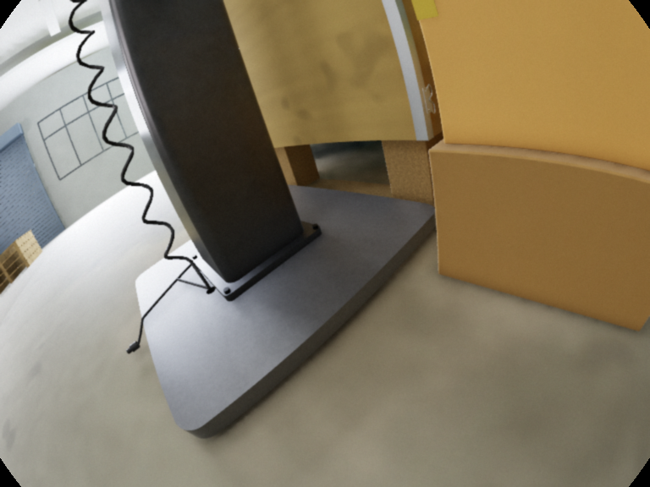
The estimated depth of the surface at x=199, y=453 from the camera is 8.1 inches.
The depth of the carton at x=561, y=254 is 7.8 inches.
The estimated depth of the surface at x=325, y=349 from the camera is 11.7 inches.
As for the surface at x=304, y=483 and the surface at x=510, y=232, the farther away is the surface at x=510, y=232.
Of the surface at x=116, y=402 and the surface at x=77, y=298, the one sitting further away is the surface at x=77, y=298.
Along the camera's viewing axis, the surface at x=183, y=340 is 12.5 inches out.
